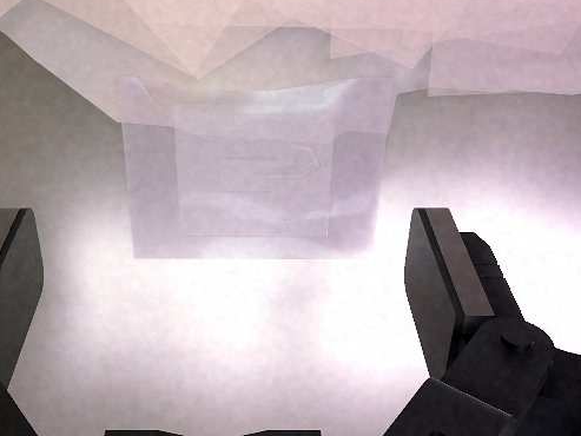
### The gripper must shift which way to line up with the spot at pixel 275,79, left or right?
right

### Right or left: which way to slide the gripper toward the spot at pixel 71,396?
left

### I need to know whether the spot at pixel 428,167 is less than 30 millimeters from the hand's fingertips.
No

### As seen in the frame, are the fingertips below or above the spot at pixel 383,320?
Above

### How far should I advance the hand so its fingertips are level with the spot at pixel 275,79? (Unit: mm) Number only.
28

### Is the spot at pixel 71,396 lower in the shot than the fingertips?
Yes

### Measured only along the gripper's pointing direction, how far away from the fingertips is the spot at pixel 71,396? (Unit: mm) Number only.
33

